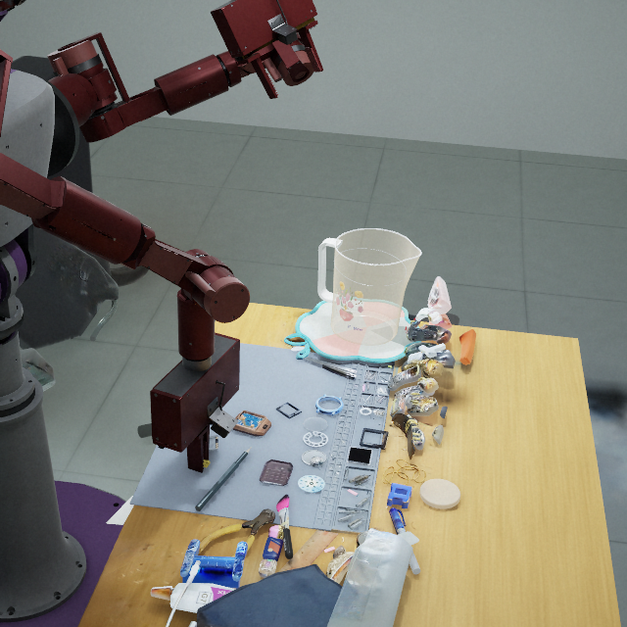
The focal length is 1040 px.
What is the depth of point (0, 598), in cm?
191.2
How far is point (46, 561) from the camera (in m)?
1.929
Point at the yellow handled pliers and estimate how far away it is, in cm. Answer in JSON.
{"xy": [265, 513], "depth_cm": 134.8}
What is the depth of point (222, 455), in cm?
146.5
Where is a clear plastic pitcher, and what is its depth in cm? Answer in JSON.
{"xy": [365, 265], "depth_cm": 162.9}
